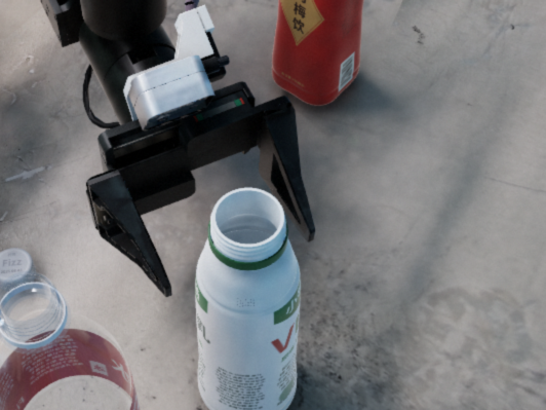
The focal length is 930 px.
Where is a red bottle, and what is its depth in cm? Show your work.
Position in the image: (313, 29)
Edge pixels: (273, 48), (360, 54)
Span in pixels = sqrt((360 - 273)**2 + (54 - 48)**2) = 87 px
Physical span ~ 6.8 cm
Distance from the camera = focal length * physical span / span in pixels = 930 * 6.8 / 87 = 72.7 cm
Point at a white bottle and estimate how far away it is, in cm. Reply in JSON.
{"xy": [247, 269], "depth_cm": 45.6}
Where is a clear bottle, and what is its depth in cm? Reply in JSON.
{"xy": [79, 402], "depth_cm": 41.0}
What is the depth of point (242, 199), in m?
0.469
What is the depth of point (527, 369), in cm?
60.8
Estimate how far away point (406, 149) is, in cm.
71.7
